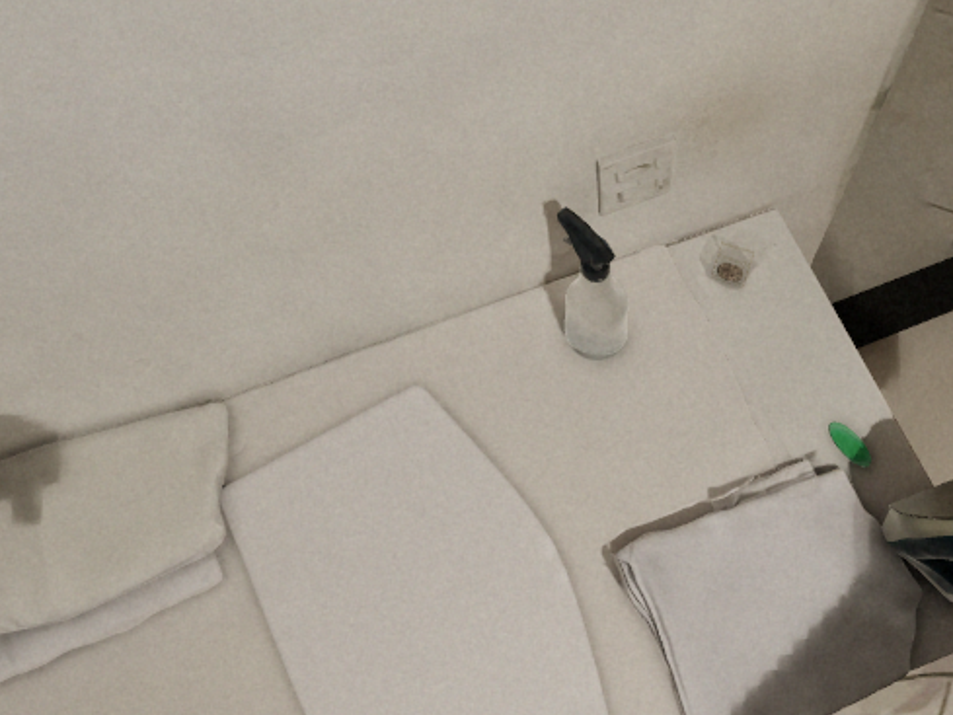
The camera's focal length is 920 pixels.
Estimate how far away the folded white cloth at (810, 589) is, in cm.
99.2
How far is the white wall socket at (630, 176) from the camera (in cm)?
101.2
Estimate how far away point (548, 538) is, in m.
1.024
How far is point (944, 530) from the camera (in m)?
0.870
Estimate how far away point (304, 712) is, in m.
0.958
